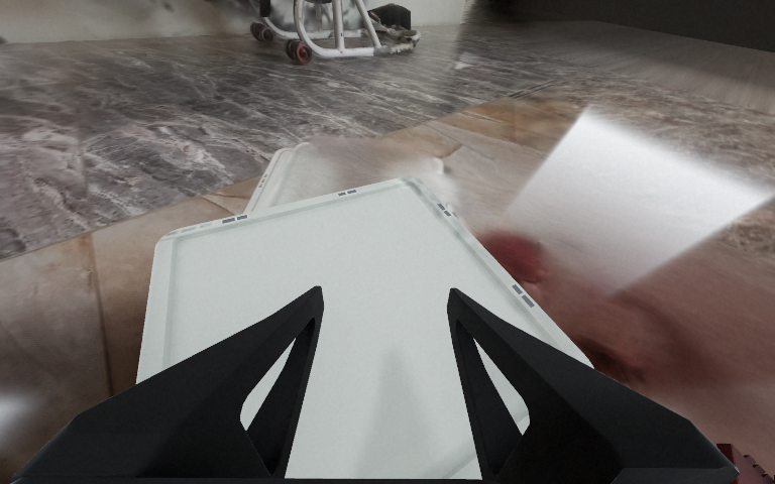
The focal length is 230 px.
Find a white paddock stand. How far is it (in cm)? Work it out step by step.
Location: (408, 41)
Edges: (250, 31), (418, 31)
Size in pixels = 418 - 250 = 168 px
Physical size ≈ 86.9 cm
Distance from the camera = focal length * physical size / size in pixels = 230 * 86.9 / 168 = 119.0 cm
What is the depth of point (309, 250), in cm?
21.7
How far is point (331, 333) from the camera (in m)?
0.171
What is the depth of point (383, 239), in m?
0.234
